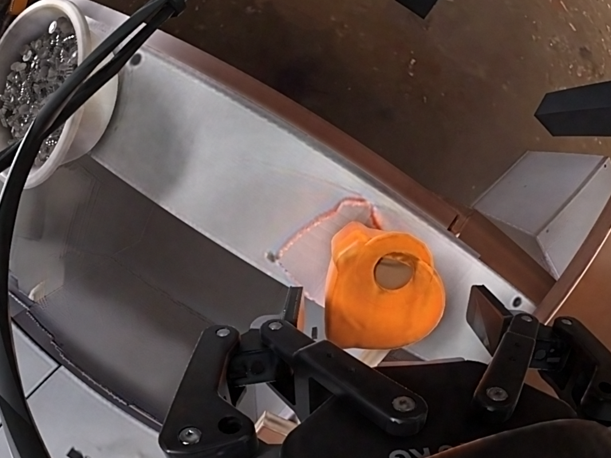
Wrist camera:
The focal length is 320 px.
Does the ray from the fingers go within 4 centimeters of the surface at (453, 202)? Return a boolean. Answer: false
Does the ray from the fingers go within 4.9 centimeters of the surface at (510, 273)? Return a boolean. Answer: false
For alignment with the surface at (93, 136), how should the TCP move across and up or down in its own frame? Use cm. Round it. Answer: 17 left / 9 up
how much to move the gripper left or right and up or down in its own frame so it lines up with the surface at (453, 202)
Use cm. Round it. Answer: 7 right / 4 up
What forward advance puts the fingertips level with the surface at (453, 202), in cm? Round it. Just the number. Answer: 8
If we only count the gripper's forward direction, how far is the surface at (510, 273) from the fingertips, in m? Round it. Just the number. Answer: 0.04
